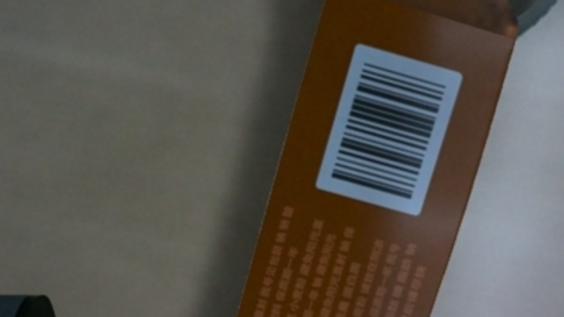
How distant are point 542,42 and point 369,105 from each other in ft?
0.27

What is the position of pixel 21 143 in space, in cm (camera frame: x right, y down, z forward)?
(-8.6, -0.5, 23.4)

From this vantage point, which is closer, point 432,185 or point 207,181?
point 432,185

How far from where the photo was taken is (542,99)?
223mm

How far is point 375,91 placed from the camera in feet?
0.57

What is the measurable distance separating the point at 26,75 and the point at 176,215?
67 millimetres

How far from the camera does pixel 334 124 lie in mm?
175

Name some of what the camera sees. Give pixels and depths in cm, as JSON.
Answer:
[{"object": "opened box", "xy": [384, 159], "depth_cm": 17.5}]

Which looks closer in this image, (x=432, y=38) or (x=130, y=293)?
(x=432, y=38)

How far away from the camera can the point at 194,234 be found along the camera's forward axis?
23.4 centimetres

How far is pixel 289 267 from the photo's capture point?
0.18 meters

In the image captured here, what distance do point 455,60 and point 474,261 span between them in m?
0.09

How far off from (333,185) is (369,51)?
3.5cm

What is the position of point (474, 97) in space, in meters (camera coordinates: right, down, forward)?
(0.049, -0.016, 0.172)

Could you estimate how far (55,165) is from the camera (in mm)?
234

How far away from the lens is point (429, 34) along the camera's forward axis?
0.17 meters

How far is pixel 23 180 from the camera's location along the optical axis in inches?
9.25
